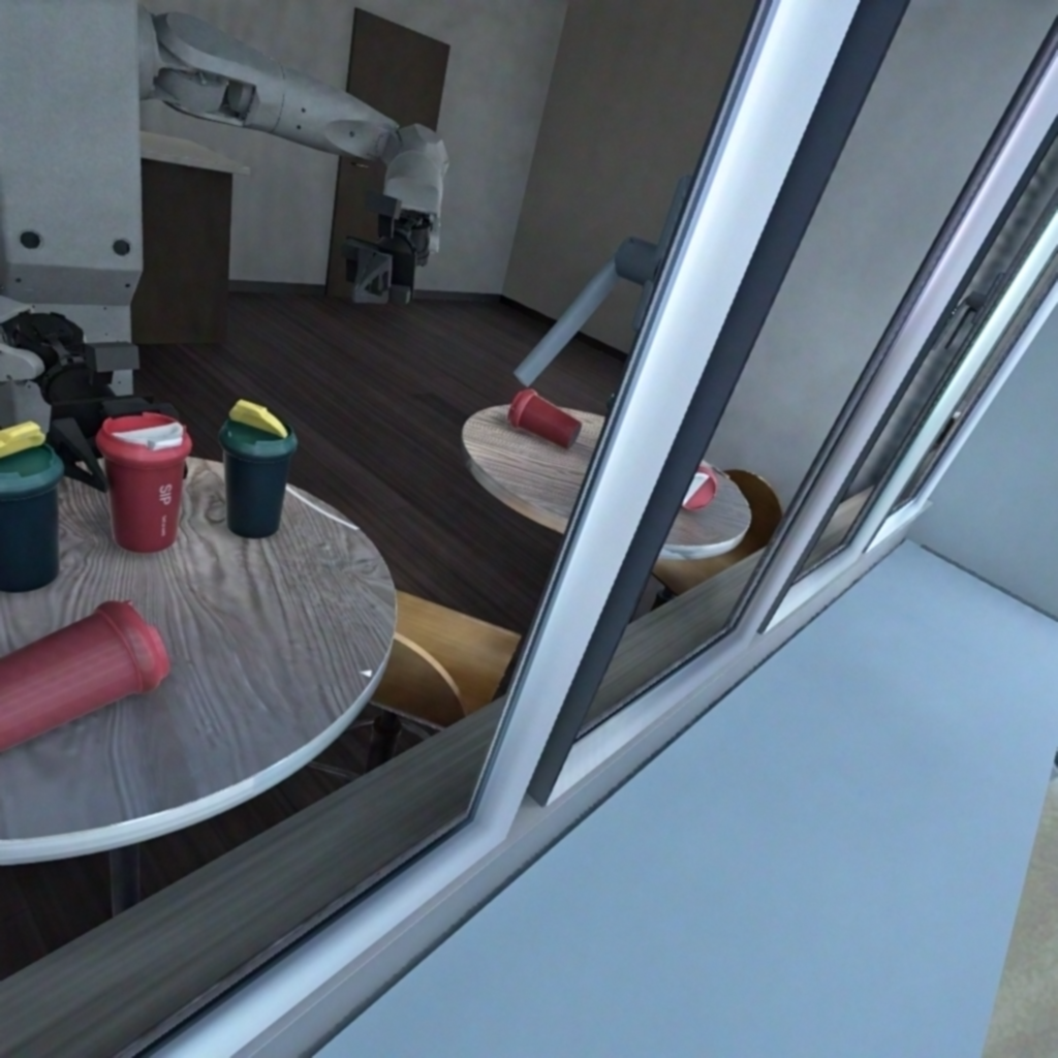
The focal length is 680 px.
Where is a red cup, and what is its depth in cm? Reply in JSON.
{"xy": [139, 496], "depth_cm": 70.2}
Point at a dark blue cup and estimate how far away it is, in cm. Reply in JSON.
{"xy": [248, 440], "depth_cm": 77.1}
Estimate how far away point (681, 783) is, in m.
0.948
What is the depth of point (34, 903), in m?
1.383
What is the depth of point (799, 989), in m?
0.745
